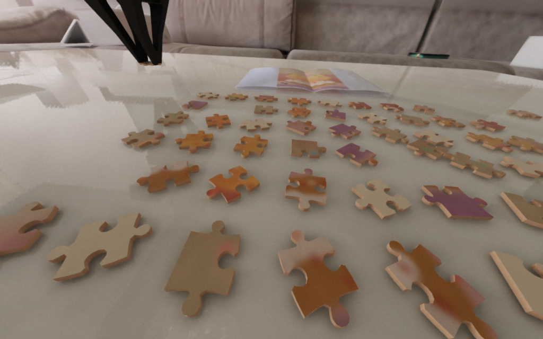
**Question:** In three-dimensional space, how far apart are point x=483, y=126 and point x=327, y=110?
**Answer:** 13.3 centimetres

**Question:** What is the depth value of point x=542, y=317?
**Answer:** 4.4 centimetres

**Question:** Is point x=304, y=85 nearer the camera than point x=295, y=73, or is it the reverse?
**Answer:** point x=304, y=85

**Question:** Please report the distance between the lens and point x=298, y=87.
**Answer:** 21.9 centimetres

